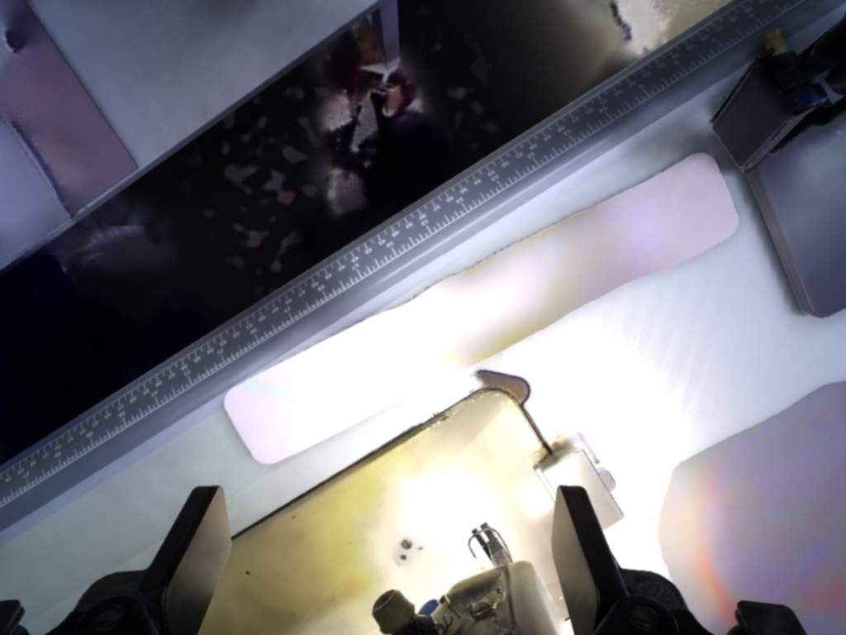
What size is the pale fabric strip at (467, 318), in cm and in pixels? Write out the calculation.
True span ~ 33.9 cm
Edge pixels: (238, 434), (727, 187)
Apparent span = sqrt((727 - 238)**2 + (434 - 187)**2) = 548 px
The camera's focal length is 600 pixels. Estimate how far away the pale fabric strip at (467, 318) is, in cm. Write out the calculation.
Depth = focal length * true span / apparent span = 600 * 33.9 / 548 = 37.1 cm
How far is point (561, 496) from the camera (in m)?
0.149
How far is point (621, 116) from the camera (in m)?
0.359
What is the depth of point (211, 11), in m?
0.618
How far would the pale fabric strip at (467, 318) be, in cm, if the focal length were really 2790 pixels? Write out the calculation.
Depth = focal length * true span / apparent span = 2790 * 33.9 / 548 = 172.6 cm
